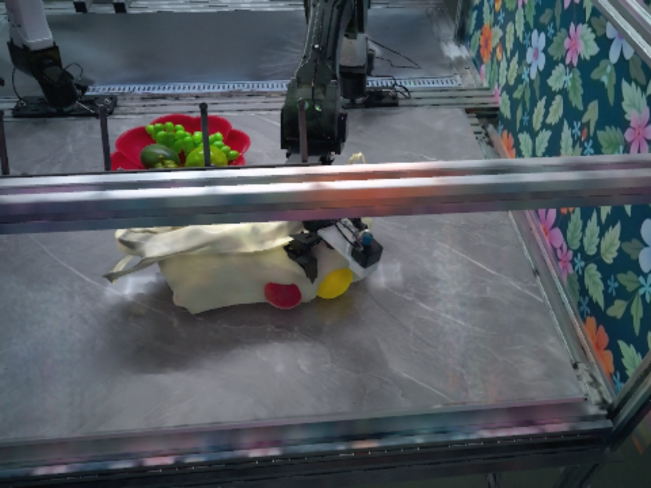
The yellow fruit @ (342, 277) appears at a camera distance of 32.3 inches.
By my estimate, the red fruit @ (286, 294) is 31.8 inches from the camera.
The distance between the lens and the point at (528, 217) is 41.1 inches.
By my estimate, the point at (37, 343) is 32.0 inches from the camera.
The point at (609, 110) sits 30.7 inches from the camera.
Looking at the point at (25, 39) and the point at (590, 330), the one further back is the point at (25, 39).
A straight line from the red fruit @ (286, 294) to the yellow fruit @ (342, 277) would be 3.3 inches long.
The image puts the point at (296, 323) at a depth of 32.5 inches.
